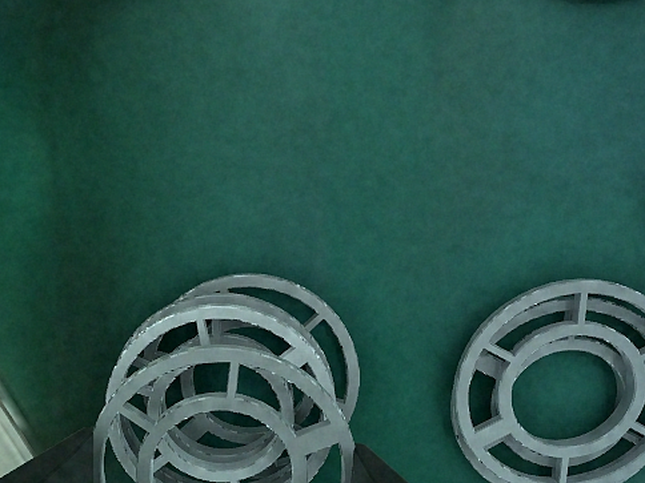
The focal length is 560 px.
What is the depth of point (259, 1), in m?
0.12
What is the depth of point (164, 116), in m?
0.13
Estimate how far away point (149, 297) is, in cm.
13.6
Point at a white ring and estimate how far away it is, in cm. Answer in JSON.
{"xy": [327, 405], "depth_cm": 10.5}
